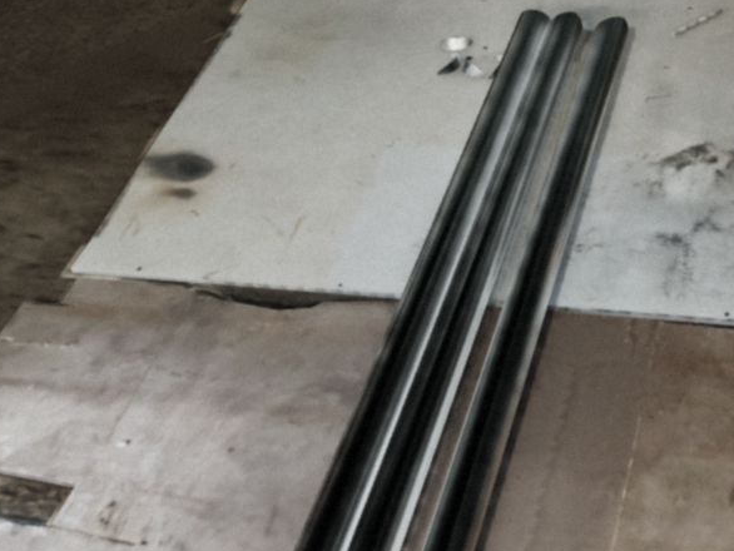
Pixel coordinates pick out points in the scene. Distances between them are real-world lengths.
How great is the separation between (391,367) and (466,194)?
35.1 cm

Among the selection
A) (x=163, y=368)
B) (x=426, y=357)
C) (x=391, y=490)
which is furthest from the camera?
(x=163, y=368)

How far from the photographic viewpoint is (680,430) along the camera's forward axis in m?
1.668

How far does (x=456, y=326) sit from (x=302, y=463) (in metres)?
0.254

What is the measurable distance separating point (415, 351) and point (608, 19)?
0.790 metres

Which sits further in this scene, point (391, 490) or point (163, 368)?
point (163, 368)

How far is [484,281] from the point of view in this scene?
1857 mm

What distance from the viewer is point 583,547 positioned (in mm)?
1555

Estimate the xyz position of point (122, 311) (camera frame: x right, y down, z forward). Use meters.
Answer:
(-0.328, 0.048, 1.985)

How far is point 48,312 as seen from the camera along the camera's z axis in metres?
2.005

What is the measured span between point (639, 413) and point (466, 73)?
0.813 meters

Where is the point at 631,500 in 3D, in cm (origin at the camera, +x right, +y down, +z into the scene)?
(29.3, 24.9, 159.7)

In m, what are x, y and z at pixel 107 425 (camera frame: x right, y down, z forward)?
(-0.318, 0.184, 1.814)

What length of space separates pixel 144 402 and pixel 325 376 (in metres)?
0.226

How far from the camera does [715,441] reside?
1.646 meters

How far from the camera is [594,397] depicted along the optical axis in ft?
5.674

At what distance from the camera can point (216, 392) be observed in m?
1.832

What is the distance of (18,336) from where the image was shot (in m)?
1.974

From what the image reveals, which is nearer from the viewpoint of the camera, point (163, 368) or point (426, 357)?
point (426, 357)

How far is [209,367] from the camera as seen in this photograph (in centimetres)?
187.0

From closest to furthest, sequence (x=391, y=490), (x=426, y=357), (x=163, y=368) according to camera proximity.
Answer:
1. (x=391, y=490)
2. (x=426, y=357)
3. (x=163, y=368)

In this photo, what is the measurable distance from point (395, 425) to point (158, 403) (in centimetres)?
31.6

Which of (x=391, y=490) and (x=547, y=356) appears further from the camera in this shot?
(x=547, y=356)
